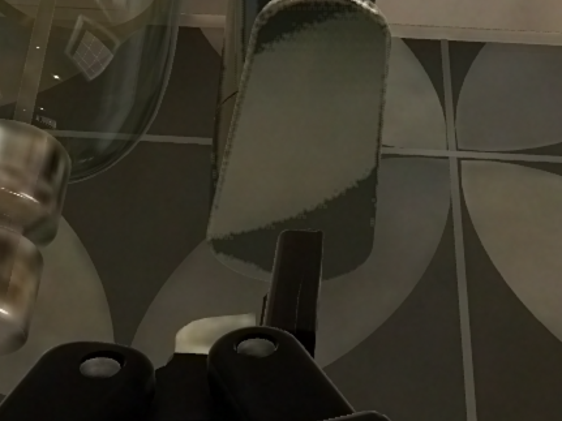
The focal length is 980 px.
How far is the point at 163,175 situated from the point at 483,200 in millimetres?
116

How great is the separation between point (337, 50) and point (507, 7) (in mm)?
211

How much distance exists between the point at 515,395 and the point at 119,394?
0.728 ft

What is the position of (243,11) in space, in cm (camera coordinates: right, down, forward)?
(-1.0, -5.2, 25.7)

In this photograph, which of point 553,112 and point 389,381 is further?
point 553,112

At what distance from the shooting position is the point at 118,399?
0.353 feet

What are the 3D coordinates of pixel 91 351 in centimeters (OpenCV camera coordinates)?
(-2.3, 1.7, 11.7)

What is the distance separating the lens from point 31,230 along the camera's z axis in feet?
0.811

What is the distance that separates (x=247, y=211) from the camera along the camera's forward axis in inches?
10.02

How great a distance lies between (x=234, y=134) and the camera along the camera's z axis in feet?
0.743

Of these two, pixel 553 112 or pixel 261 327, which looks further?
pixel 553 112

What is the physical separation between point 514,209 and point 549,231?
1.5 cm

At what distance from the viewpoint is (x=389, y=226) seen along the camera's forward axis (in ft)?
1.129

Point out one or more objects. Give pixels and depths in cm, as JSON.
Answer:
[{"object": "chrome tap handle", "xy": [310, 138], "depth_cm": 22.6}, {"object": "clear glass soap dispenser", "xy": [0, 47], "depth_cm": 24.6}]

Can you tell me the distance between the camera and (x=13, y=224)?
0.796 feet

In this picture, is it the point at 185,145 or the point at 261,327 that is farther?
the point at 185,145

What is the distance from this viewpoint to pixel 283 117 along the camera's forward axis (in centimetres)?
22.0

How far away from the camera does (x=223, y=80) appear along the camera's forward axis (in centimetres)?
29.0
